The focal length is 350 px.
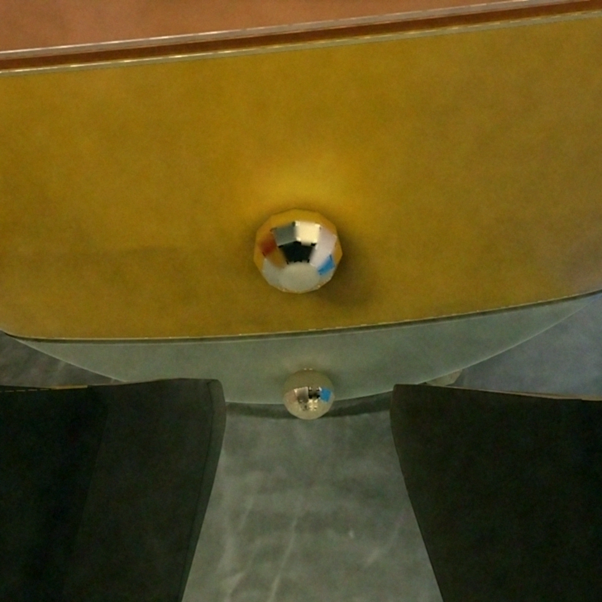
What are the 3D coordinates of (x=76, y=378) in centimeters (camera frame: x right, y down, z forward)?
(-14.4, 5.0, 22.3)

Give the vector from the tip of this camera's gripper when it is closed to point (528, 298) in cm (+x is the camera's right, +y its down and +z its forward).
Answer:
(7.5, -1.9, 2.8)

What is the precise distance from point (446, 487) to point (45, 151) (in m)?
0.10

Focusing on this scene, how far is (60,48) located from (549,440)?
87 millimetres

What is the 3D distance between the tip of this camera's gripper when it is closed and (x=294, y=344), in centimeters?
3.6

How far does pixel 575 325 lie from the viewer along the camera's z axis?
0.23 meters

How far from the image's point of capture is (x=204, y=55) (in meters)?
0.06

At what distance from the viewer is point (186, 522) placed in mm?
65

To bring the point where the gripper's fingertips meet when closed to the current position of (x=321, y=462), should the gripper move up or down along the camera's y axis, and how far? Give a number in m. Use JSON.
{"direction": "down", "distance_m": 0.066}

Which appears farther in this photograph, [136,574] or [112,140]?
[112,140]

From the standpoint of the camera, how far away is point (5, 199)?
0.08 metres

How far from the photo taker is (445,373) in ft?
0.53

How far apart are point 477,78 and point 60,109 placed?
0.08m

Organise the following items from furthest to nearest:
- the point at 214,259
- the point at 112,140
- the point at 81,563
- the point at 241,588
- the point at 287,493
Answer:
the point at 287,493 → the point at 241,588 → the point at 214,259 → the point at 112,140 → the point at 81,563

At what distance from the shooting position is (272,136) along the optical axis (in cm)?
6.8

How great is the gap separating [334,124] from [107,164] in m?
0.05

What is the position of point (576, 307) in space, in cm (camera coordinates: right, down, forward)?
(10.1, 0.2, 12.7)

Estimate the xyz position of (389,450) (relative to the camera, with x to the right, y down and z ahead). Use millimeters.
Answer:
(47, 79, 183)

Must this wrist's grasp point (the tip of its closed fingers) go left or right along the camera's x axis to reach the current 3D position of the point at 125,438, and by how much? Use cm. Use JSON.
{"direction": "left", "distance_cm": 2.2}

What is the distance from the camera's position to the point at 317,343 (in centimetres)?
12.4

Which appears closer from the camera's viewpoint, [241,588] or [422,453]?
[422,453]

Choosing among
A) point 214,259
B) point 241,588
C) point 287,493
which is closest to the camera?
point 214,259

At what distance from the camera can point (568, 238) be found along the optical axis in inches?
3.78

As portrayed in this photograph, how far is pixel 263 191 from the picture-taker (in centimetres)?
7.6

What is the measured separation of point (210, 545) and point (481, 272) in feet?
0.54

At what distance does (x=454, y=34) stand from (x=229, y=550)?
197mm

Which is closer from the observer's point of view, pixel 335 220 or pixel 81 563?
pixel 81 563
